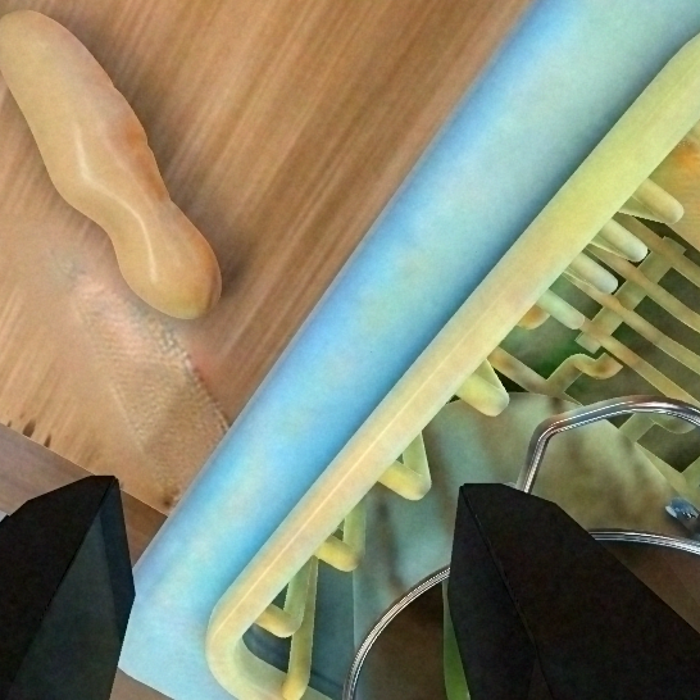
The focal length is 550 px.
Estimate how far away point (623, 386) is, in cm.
17.0
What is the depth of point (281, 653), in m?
0.153
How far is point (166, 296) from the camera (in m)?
0.171
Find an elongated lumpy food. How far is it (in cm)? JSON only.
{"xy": [50, 66], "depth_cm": 14.9}
